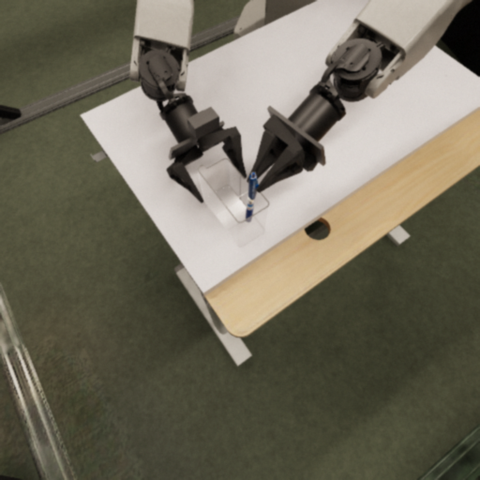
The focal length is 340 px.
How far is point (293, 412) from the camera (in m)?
1.094
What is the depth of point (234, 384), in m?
1.130
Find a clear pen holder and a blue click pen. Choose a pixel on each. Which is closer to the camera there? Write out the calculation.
Clear pen holder: at (232, 195), depth ~ 62.9 cm
Blue click pen: at (251, 193), depth ~ 53.1 cm
Compare the depths: 53.1 < 62.9
Closer: blue click pen
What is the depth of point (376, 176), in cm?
69.4
